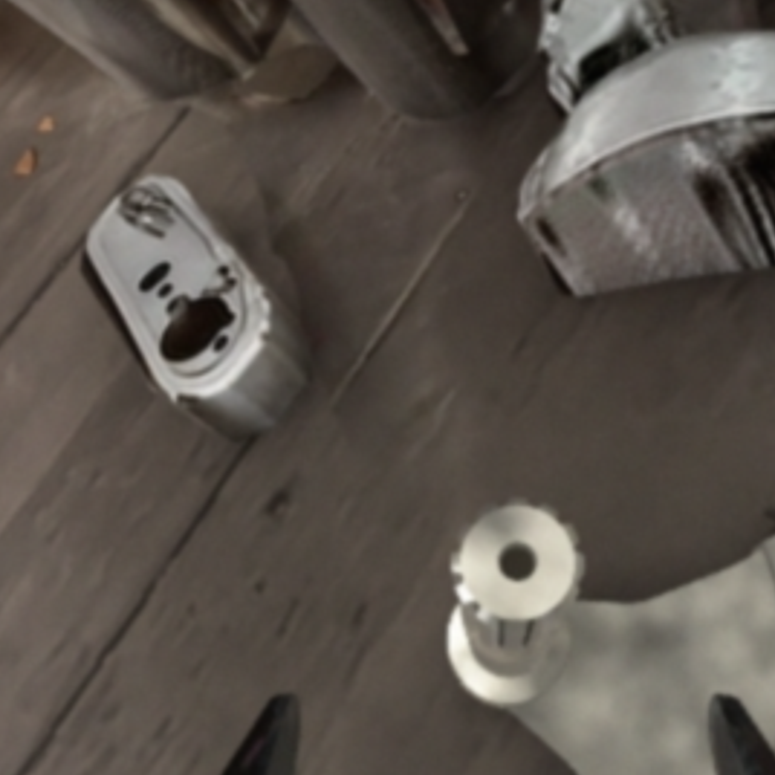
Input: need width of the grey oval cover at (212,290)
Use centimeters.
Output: approximately 5.2 cm
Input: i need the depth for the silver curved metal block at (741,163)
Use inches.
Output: approximately 8.6 in
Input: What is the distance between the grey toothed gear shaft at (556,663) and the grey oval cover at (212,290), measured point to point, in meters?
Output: approximately 0.186 m
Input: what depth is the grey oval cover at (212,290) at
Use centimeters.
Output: approximately 30.6 cm
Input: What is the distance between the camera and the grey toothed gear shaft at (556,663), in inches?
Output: approximately 7.7 in
